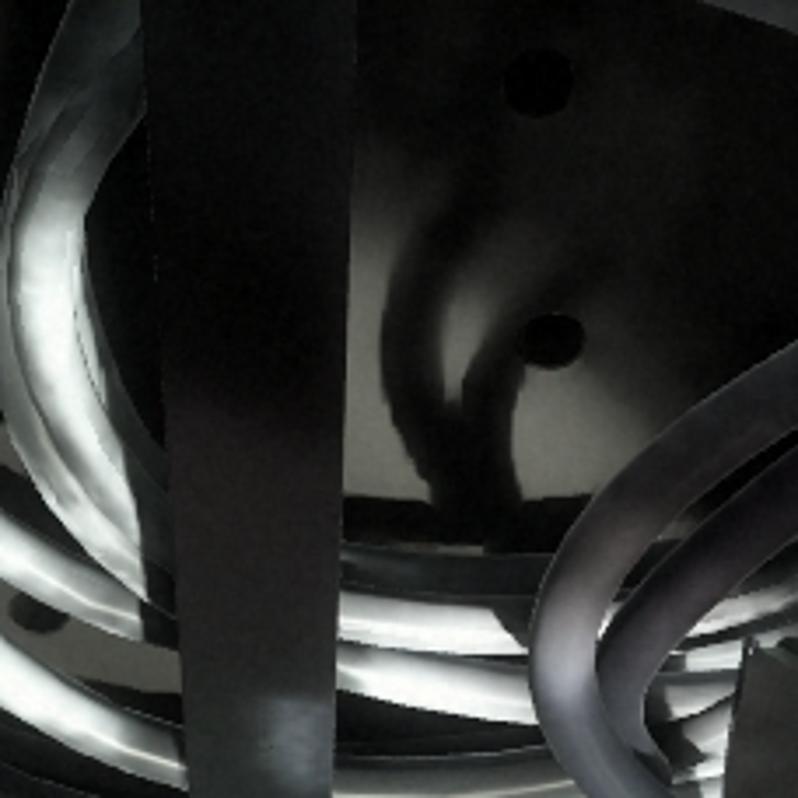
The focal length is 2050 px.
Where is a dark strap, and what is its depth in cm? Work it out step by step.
Position in the image: (236, 162)
Edge pixels: (158, 322), (346, 322)
Span in the image = 346 − 158 = 188 px
Real span ≈ 1.2 cm
Depth = focal length × real span / span in the image = 2050 × 1.2 / 188 = 13.1 cm
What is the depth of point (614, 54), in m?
0.17
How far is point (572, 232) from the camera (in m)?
0.17
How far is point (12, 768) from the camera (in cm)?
19.1
